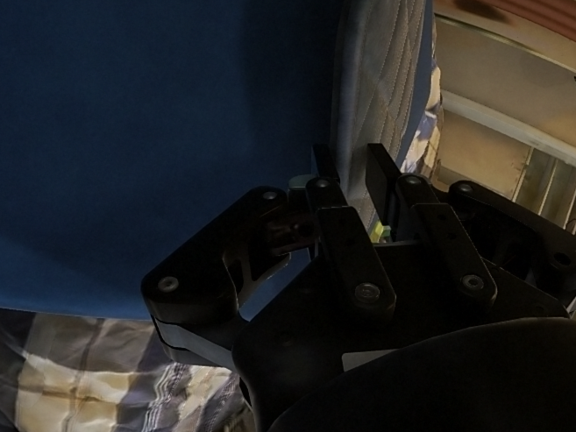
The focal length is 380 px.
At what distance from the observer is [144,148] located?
0.100 m

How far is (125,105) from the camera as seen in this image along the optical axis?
0.088 metres

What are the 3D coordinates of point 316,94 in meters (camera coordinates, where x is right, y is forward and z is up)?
(0.014, 0.178, 0.060)

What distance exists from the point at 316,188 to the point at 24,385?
1.520ft

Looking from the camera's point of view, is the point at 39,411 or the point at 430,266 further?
the point at 39,411

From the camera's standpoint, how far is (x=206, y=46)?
103 mm

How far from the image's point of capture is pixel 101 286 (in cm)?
10.6

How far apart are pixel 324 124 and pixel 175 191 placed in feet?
0.354

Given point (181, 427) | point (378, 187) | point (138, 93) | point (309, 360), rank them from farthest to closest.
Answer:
1. point (181, 427)
2. point (378, 187)
3. point (138, 93)
4. point (309, 360)

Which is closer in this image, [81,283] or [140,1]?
[140,1]

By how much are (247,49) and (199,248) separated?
2.74 inches

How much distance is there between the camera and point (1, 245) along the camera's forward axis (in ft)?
0.232

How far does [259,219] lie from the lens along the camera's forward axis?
11.2 cm

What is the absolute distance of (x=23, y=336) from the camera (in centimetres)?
35.5

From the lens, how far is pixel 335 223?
0.099m

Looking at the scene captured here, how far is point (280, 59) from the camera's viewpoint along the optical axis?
0.139 meters

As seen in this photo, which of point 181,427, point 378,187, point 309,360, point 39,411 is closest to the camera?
point 309,360

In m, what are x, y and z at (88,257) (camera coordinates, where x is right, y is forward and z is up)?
(-0.057, 0.098, -0.012)

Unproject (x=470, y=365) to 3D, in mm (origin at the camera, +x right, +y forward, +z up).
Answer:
(21, 37, -17)

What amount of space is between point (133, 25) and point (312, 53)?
3.82 inches

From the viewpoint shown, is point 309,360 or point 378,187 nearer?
point 309,360

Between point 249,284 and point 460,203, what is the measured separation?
0.246 feet
